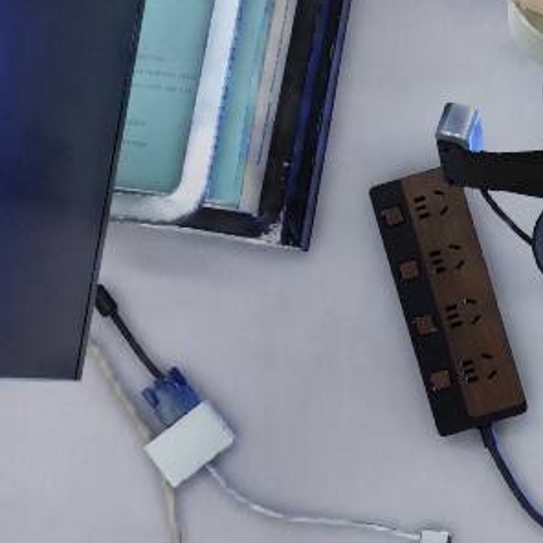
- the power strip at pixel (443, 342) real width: 6.7cm
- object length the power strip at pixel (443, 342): 20.8cm
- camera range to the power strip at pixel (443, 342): 104.7cm
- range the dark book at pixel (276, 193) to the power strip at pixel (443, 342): 16.3cm
